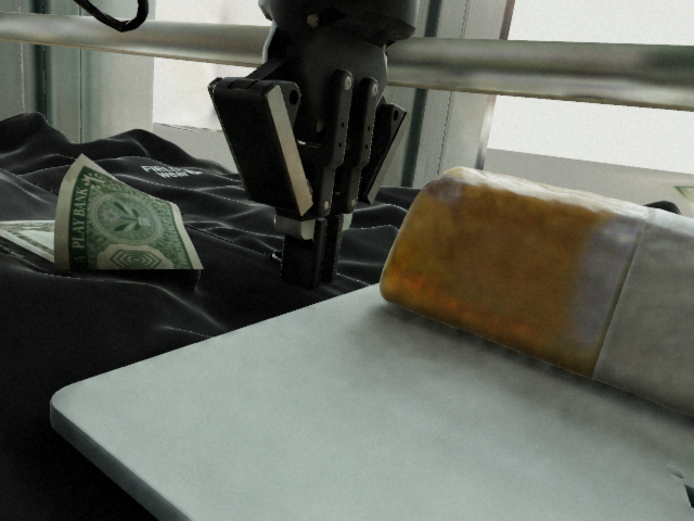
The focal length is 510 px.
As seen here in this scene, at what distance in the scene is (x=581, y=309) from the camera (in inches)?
6.61

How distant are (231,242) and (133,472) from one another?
0.21 meters

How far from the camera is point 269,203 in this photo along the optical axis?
0.764 ft

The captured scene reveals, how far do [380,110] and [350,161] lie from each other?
0.04 m

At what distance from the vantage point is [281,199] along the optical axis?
22.6 cm

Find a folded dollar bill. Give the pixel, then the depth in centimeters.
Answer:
(136, 234), 23.7 centimeters

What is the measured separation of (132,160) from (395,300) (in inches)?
13.39

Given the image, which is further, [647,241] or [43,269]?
[43,269]

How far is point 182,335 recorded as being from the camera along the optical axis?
182mm

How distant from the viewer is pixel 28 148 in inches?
18.27

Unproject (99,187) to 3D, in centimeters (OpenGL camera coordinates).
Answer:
(-11.4, 3.4, -23.8)

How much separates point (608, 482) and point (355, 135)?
0.18 meters

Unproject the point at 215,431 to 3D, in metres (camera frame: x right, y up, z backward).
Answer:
(-0.031, -0.040, -0.121)

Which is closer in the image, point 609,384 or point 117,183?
point 609,384

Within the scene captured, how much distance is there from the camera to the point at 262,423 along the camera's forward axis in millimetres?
127

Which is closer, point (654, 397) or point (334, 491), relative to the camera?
point (334, 491)

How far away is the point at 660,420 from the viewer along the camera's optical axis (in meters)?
0.16

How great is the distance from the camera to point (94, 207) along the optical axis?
22.9cm
